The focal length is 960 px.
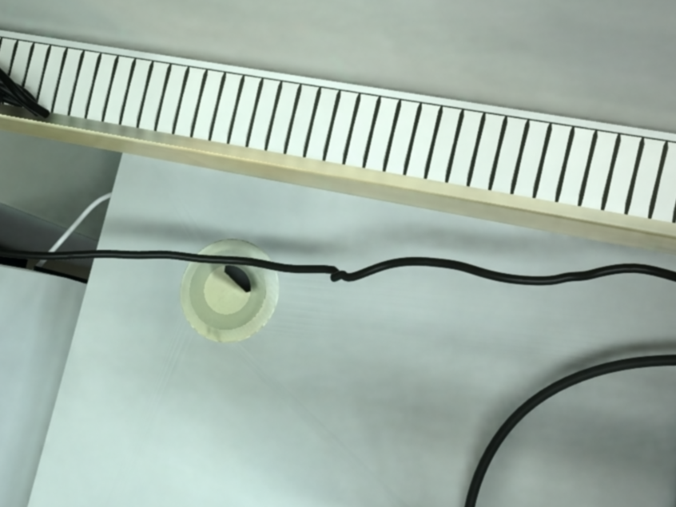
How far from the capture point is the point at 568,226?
22.35 inches

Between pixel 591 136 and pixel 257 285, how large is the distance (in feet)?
0.954

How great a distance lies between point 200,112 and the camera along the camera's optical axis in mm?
611

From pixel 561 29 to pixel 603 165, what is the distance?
0.118 meters

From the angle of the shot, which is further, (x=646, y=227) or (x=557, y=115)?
(x=557, y=115)

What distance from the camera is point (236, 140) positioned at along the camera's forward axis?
0.604 m

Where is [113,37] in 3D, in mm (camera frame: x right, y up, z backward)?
(-147, 142, -636)

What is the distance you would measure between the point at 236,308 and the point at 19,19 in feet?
0.837

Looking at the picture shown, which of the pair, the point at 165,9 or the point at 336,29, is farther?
the point at 165,9

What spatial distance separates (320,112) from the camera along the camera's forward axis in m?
0.590

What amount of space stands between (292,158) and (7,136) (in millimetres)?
317

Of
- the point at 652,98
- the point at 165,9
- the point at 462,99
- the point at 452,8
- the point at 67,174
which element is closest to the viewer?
the point at 452,8

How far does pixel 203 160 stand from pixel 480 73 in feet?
0.652

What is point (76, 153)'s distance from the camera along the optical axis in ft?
2.936

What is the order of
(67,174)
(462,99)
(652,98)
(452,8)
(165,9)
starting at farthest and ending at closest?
1. (67,174)
2. (462,99)
3. (165,9)
4. (652,98)
5. (452,8)

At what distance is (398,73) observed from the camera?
570 millimetres

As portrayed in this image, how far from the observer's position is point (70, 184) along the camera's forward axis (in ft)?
2.938

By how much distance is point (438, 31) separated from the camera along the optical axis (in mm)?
488

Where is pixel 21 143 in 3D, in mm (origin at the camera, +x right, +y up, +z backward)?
(-266, 92, -812)

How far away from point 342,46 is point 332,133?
0.061 m

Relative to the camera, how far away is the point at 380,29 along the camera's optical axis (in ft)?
1.657

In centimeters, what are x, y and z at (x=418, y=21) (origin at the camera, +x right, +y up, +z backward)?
(4.0, 11.6, -48.1)

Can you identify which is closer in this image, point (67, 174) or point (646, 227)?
point (646, 227)
